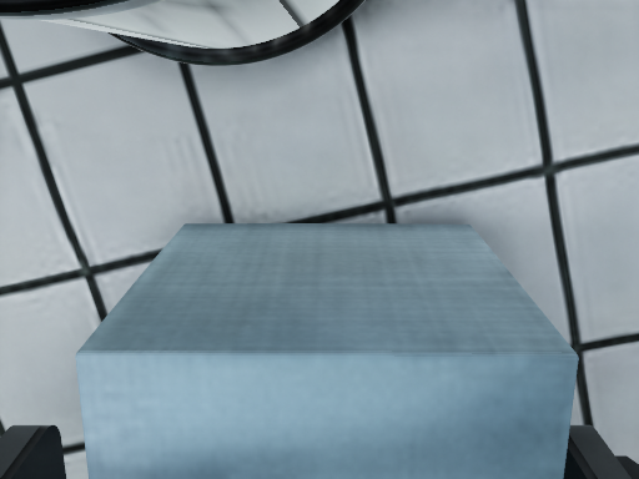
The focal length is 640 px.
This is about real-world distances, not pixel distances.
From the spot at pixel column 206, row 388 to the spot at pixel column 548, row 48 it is 10.7 centimetres.
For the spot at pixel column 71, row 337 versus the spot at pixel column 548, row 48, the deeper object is the spot at pixel column 71, row 337.
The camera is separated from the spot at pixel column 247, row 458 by 9.3 centimetres.
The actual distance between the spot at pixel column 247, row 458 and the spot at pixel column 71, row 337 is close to 9.1 centimetres.
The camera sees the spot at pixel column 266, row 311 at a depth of 10.2 centimetres.
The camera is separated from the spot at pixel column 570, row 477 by 10.1 centimetres.
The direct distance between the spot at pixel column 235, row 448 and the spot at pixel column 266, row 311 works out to 2.2 centimetres.
